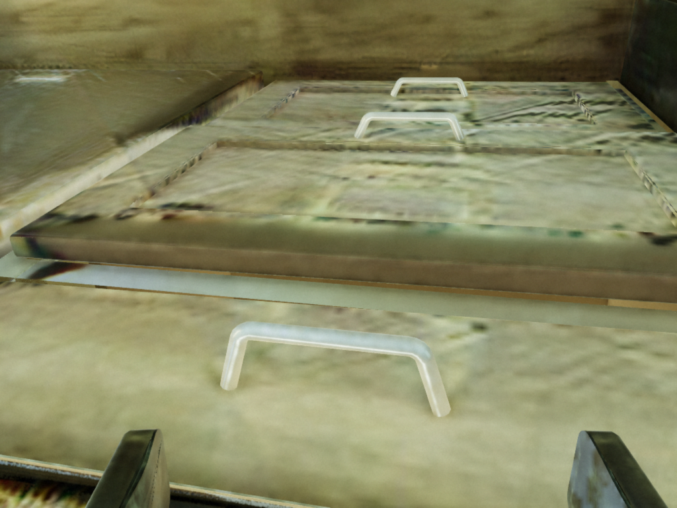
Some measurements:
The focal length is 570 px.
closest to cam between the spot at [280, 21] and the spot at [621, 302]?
The spot at [621, 302]
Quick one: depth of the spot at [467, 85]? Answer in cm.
78.7 centimeters
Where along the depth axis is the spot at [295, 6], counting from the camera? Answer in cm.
93.0 centimeters
